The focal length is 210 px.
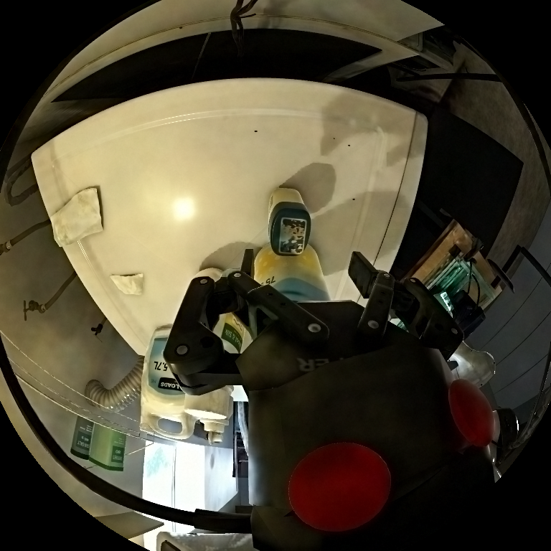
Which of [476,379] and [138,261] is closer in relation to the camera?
[138,261]

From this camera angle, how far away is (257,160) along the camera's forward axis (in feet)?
0.767

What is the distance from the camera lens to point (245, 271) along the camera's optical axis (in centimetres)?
12.4

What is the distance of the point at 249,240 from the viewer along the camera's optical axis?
314mm

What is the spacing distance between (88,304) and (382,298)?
942mm

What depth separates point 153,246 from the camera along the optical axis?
0.308 metres

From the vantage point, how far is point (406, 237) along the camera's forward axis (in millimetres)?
1516

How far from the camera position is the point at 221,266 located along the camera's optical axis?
0.346m

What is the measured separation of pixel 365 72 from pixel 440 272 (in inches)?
29.91

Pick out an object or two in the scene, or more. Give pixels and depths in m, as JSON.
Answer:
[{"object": "small tub", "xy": [275, 199], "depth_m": 0.228}, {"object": "curled cream sheet", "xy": [87, 219], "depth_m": 0.239}, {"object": "small cream sheet", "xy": [127, 288], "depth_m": 0.357}]

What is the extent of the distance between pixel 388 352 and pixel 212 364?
6.0cm

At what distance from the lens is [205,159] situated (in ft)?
0.745

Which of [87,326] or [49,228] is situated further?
[87,326]

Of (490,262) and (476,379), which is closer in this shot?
(476,379)

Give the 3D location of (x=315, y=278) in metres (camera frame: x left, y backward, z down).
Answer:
(-0.050, -0.257, 0.003)

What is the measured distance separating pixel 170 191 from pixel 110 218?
13.0 centimetres

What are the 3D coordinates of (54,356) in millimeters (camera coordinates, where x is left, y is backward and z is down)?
(728, -368, 269)

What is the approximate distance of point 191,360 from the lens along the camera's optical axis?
0.215ft
